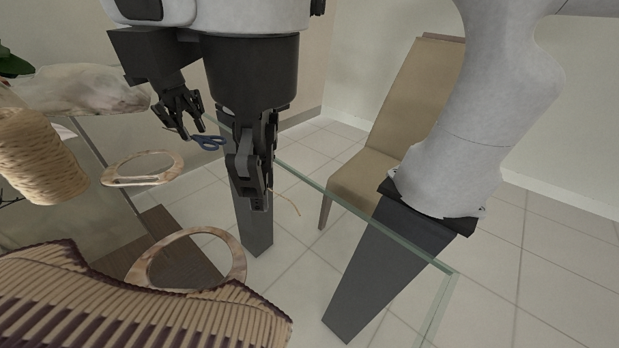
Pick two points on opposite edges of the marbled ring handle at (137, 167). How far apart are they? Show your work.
True size ~ 16.9 cm
Endpoints: (103, 169), (183, 166)
Size in pixels = sqrt((183 - 103)**2 + (169 - 166)**2) = 80 px
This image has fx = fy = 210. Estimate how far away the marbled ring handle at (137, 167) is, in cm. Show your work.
Distance = focal length * true size / size in pixels = 210 * 16.9 / 80 = 44.4 cm
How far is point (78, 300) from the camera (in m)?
0.170
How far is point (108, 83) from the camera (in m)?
0.636
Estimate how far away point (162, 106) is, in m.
0.480
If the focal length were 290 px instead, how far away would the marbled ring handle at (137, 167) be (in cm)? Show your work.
Distance = focal length * true size / size in pixels = 290 * 16.9 / 80 = 61.3 cm
